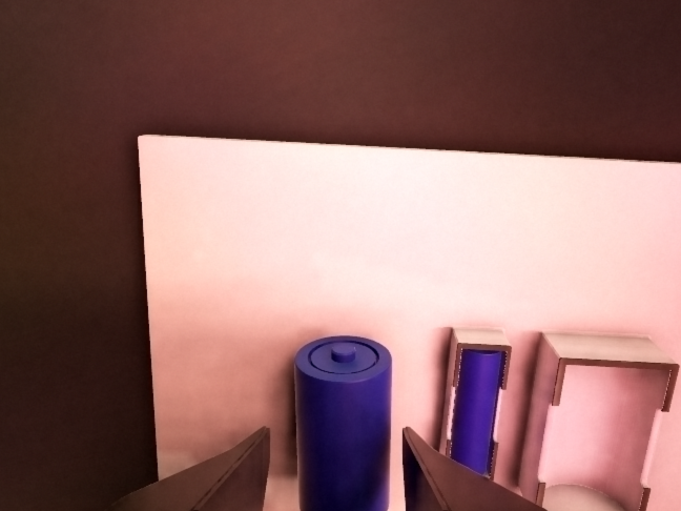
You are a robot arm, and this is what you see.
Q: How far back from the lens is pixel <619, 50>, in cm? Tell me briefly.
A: The depth is 17.0 centimeters.
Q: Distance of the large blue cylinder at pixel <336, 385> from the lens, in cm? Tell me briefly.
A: Depth: 16.7 centimeters.
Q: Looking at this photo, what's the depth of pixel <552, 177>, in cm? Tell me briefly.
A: Estimated at 17.7 centimeters.
